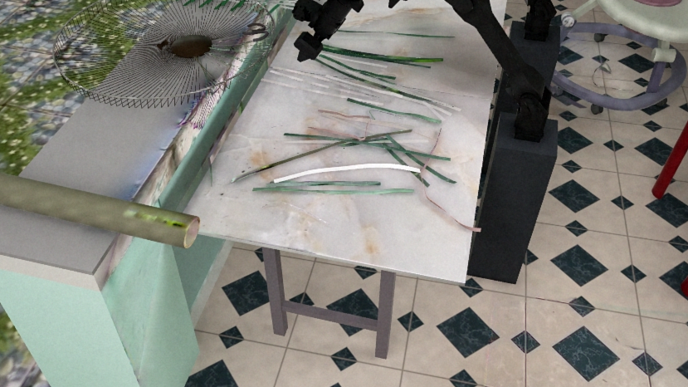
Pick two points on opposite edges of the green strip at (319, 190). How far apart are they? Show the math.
True size ~ 35.0 cm
Edge pixels: (252, 190), (414, 191)
Apparent size = sqrt((414 - 252)**2 + (191 - 190)**2) = 162 px
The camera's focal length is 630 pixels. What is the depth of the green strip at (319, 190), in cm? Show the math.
Depth = focal length * true size / apparent size = 630 * 35.0 / 162 = 136.1 cm
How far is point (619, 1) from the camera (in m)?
2.273
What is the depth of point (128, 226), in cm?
105.8
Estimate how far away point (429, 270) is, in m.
1.221
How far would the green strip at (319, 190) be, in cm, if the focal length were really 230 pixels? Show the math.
Depth = focal length * true size / apparent size = 230 * 35.0 / 162 = 49.7 cm
